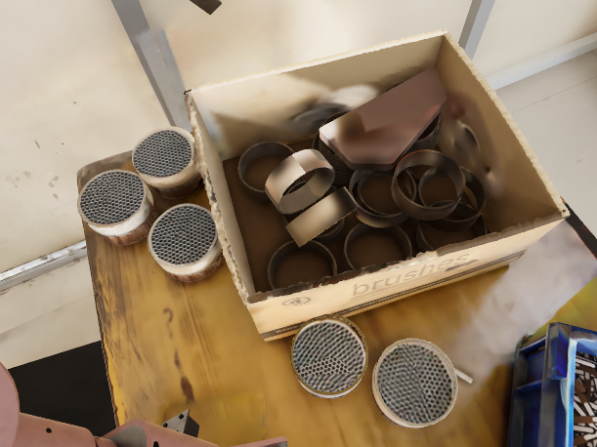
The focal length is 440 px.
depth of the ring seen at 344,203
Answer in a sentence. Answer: From where the picture was taken, the ring seen at 344,203 is about 47.6 cm away.
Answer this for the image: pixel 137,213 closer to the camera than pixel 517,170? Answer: no
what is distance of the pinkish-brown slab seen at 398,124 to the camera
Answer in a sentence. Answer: From the viewpoint of this photo, the pinkish-brown slab seen at 398,124 is 54.5 cm away.
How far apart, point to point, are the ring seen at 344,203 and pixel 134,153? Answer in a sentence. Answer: The ring seen at 344,203 and pixel 134,153 sit about 30.1 cm from each other.
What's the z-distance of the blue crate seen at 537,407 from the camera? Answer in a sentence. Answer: The blue crate seen at 537,407 has a depth from the camera of 43.8 cm.
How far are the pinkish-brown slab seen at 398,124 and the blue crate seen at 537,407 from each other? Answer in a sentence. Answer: The blue crate seen at 537,407 lies at a distance from the pinkish-brown slab seen at 398,124 of about 34.4 cm.
